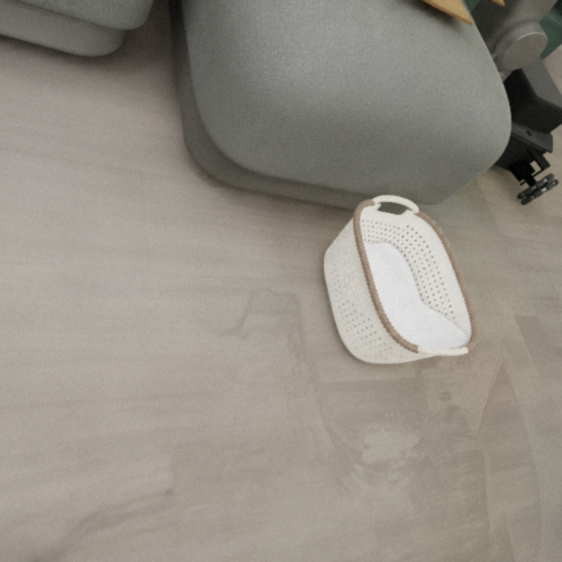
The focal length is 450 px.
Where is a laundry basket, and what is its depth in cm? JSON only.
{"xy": [388, 327], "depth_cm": 70.9}
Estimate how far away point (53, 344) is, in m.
0.598
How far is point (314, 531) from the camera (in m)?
0.654
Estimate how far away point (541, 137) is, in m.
1.381
